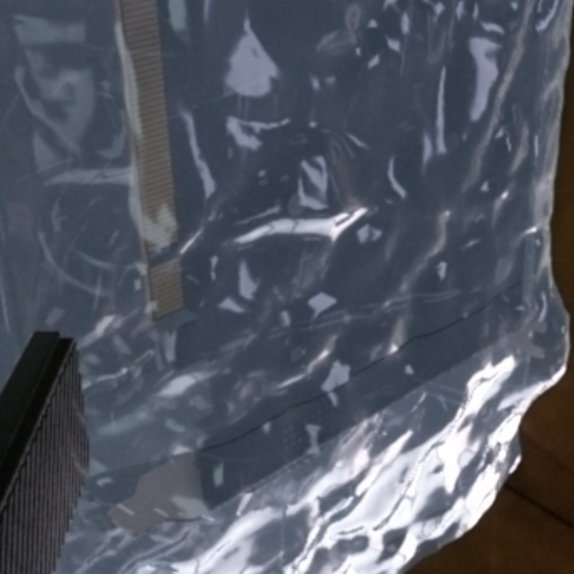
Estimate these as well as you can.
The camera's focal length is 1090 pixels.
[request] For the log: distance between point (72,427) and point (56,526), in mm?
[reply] 12 mm.
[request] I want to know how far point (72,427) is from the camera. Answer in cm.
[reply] 13.0 cm.
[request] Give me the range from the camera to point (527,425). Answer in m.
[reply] 0.313 m.
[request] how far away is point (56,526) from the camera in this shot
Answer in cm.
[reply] 12.3 cm.
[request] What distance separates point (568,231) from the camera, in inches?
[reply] 10.9 in.
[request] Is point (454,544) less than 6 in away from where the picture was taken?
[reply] No.
